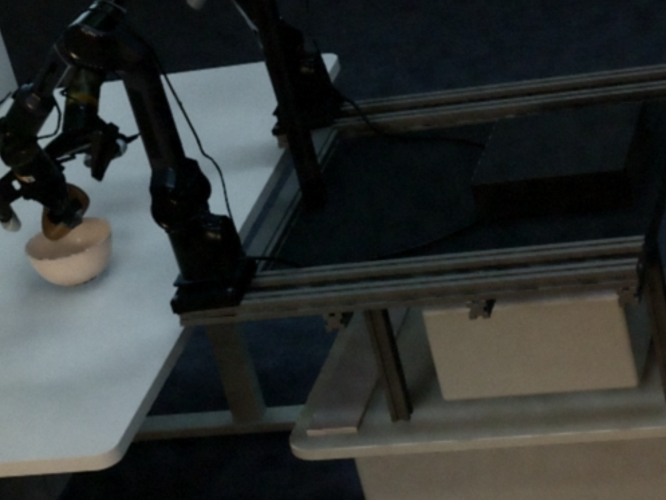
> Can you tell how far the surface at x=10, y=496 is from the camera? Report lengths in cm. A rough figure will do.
Estimated at 448cm.
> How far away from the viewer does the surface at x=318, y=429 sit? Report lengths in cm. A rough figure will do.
Close to 371cm.
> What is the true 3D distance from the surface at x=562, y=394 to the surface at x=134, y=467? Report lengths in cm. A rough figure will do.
135cm or so.
